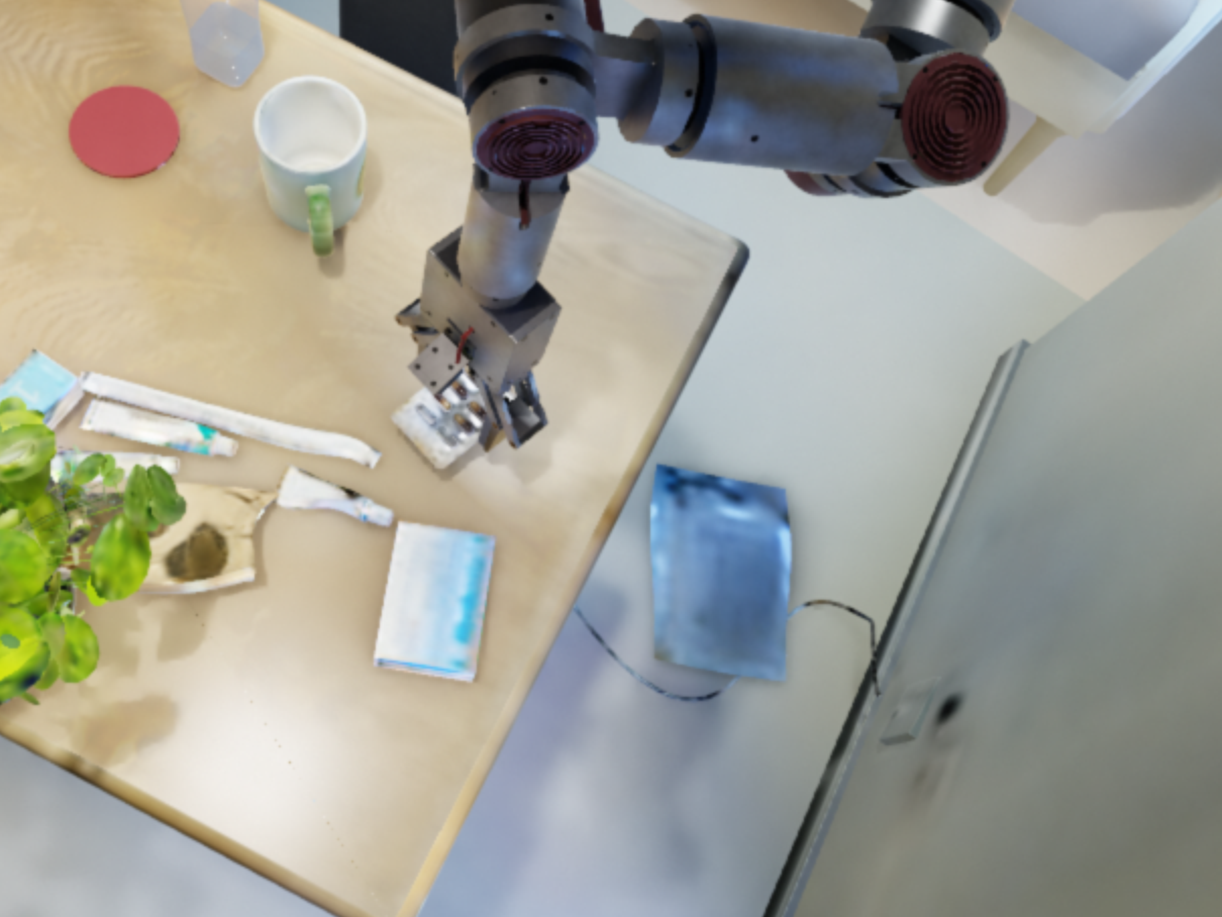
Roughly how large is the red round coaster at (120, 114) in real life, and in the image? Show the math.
Actual span ≈ 9.0 cm
Opposite edges: (68, 131), (179, 131)
Span in pixels = 179 − 68 = 111 px
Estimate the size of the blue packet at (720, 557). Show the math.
Actual span ≈ 28.6 cm
Opposite edges: (720, 477), (720, 672)
Span in pixels = 672 − 477 = 195 px
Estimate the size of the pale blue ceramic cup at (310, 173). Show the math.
Actual span ≈ 11.9 cm
Opposite edges: (310, 77), (310, 231)
Span in pixels = 231 − 77 = 154 px
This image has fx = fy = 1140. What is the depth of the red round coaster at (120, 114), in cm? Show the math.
Depth = focal length × actual span ÷ span in pixels = 1140 × 9.0 ÷ 111 = 92.4 cm
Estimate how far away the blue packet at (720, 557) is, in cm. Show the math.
Depth = focal length × actual span ÷ span in pixels = 1140 × 28.6 ÷ 195 = 167.2 cm
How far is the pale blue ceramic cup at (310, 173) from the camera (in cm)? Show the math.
Depth = focal length × actual span ÷ span in pixels = 1140 × 11.9 ÷ 154 = 88.1 cm
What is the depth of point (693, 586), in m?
1.618
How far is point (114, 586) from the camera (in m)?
0.667
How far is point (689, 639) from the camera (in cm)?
159.7
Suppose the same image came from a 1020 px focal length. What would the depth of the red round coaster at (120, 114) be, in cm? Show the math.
Depth = focal length × actual span ÷ span in pixels = 1020 × 9.0 ÷ 111 = 82.7 cm
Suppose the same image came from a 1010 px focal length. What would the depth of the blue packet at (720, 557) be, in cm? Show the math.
Depth = focal length × actual span ÷ span in pixels = 1010 × 28.6 ÷ 195 = 148.1 cm
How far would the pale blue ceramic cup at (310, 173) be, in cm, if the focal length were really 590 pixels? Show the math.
Depth = focal length × actual span ÷ span in pixels = 590 × 11.9 ÷ 154 = 45.6 cm
